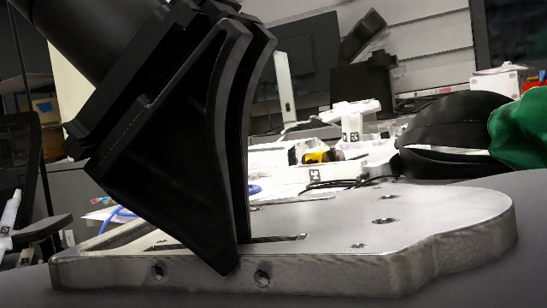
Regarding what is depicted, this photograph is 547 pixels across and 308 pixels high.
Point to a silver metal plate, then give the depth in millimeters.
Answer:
(353, 263), 210 millimeters

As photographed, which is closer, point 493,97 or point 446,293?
point 446,293

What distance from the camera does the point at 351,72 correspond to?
5.993ft

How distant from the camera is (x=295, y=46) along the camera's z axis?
210.9 centimetres

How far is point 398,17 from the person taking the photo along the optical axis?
1.97 meters

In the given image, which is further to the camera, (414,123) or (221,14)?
(414,123)

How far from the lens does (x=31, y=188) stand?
1.52 meters

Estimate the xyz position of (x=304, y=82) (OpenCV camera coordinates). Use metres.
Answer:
(0.141, -0.324, 2.123)

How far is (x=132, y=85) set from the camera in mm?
229

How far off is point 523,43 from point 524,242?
181.2 cm

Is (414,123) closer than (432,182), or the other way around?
(432,182)

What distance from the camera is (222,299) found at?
0.23 meters

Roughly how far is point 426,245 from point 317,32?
1936mm

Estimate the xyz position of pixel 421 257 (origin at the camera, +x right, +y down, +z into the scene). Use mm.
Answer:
(67, 47, 213)

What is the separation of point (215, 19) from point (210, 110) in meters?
0.04

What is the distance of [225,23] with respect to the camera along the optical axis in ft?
0.63

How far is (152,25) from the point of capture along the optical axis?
196 mm

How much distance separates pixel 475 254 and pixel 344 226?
6.9cm
